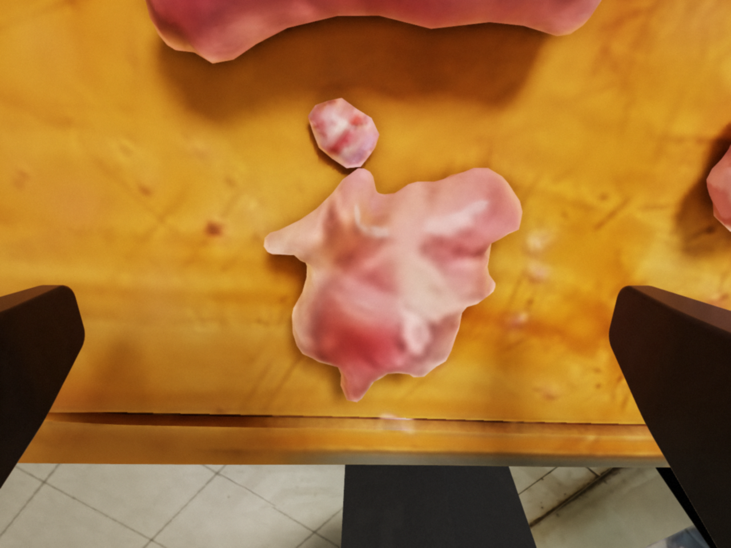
- L/R of the point at [709, 202] w.r.t. gripper: Right
- fingertip-to-point at [146, 219] displacement: 0.04 m left, then 0.01 m up, then 0.03 m forward
- the point at [431, 385] sideways distance from gripper: 0.02 m right
- the point at [431, 385] camera distance: 0.12 m
